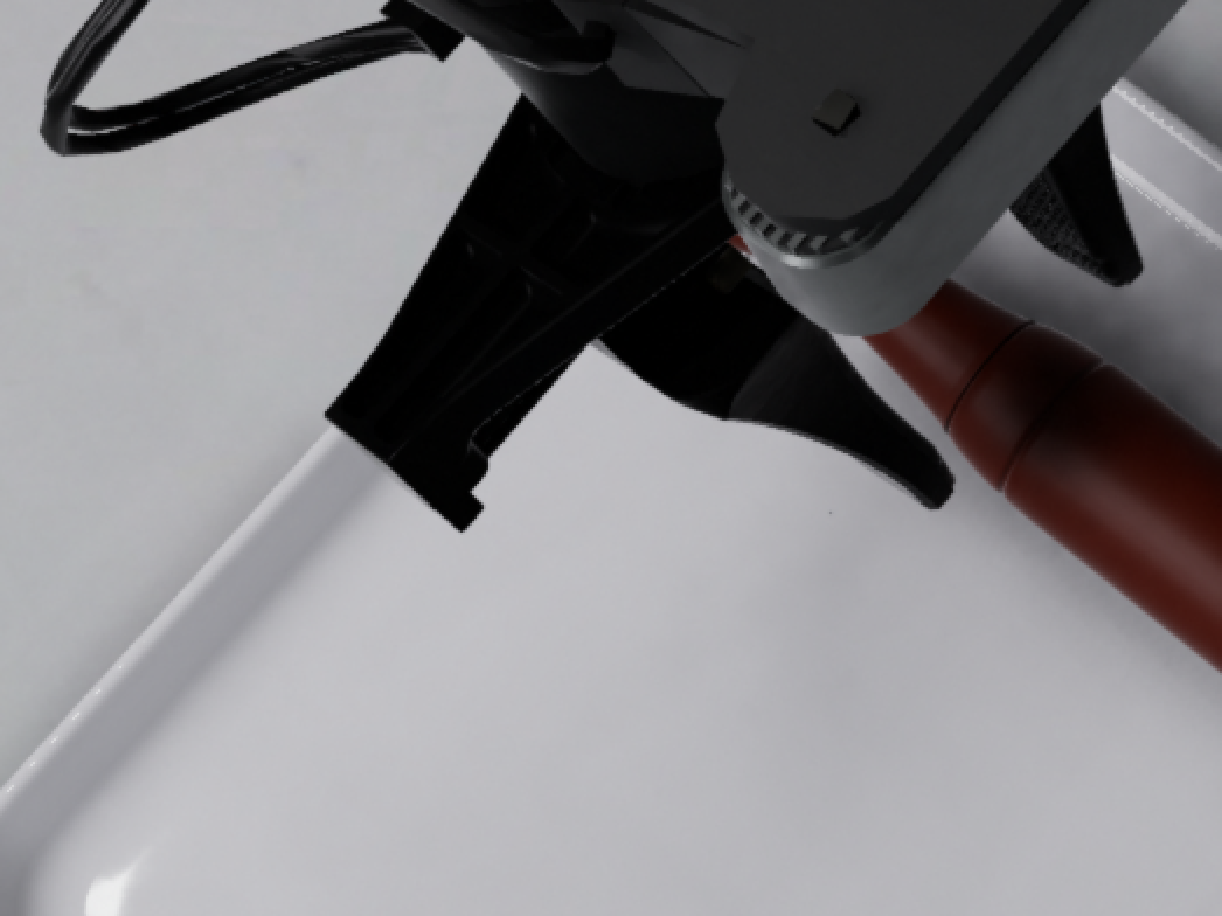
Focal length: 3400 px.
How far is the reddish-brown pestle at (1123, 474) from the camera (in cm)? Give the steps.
Real size ≈ 3.1 cm
Edge pixels: (1065, 548), (1175, 409)
Size in pixels = √((1175 − 1065)² + (548 − 409)²) = 177 px
Depth = focal length × real size ÷ size in pixels = 3400 × 3.1 ÷ 177 = 59.5 cm
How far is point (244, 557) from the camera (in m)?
0.61
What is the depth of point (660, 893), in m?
0.59
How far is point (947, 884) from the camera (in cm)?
59.4
